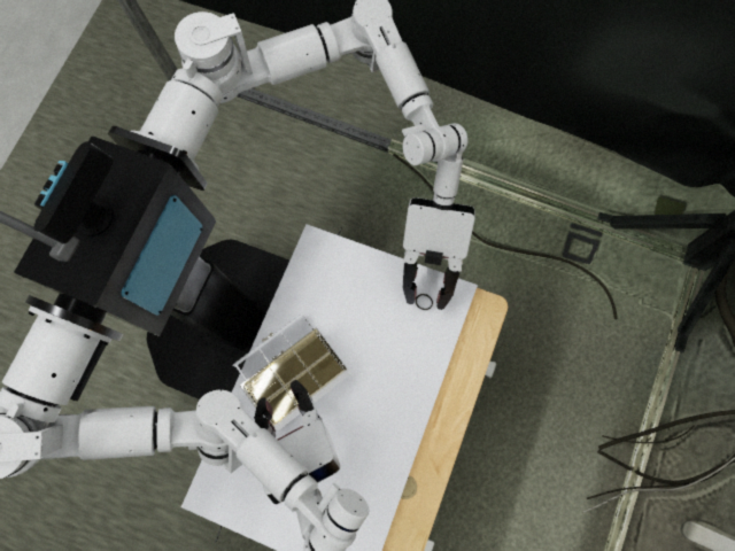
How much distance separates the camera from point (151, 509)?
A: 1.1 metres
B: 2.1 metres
B
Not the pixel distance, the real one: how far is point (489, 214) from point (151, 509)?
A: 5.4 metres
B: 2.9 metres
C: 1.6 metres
C
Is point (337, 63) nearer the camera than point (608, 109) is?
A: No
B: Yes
A
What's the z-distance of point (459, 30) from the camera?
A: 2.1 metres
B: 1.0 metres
A
